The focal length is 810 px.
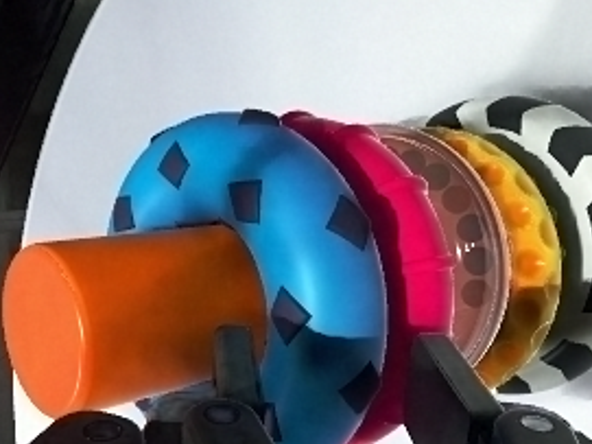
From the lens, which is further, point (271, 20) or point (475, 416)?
point (271, 20)

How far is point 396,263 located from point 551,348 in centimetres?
10.5

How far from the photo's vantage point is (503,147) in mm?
279

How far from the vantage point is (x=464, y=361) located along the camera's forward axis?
0.509 feet

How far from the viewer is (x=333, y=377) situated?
0.567ft

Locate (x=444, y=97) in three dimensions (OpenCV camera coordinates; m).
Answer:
(0.056, -0.047, 0.323)

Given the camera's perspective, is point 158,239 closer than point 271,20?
Yes

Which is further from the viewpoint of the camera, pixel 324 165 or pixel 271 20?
pixel 271 20

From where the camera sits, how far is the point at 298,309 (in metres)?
0.172

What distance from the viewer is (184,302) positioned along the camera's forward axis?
0.178m

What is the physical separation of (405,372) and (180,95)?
0.949 feet

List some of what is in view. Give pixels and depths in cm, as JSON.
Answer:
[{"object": "blue ring", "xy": [328, 276], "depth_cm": 17.1}]

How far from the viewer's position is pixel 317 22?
14.45 inches

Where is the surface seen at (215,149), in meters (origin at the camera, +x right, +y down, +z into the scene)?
(-0.019, -0.017, 0.189)

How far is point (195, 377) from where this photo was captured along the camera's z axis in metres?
0.188

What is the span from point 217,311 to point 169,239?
0.021m

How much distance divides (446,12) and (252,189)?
0.170 metres

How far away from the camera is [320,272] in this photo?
17.1 centimetres
